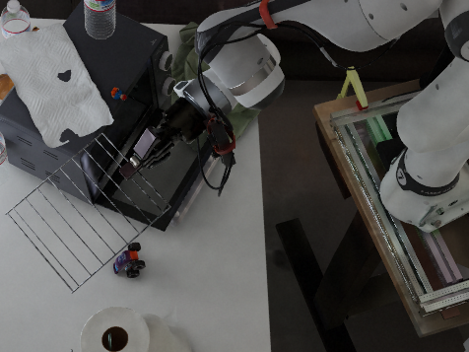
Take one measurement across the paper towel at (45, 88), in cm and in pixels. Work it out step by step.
Actual span ≈ 15.1 cm
Edges: (22, 101), (84, 67)
Span in pixels = √((84 − 22)² + (101 − 67)²) = 71 px
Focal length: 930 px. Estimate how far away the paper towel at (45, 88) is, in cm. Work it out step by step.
Distance = focal length × actual span / span in pixels = 930 × 15.1 / 71 = 197.8 cm
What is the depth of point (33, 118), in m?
1.84
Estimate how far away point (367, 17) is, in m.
1.42
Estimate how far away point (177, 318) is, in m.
1.90
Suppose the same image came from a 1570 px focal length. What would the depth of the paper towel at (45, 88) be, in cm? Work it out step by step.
Distance = focal length × actual span / span in pixels = 1570 × 15.1 / 71 = 333.9 cm
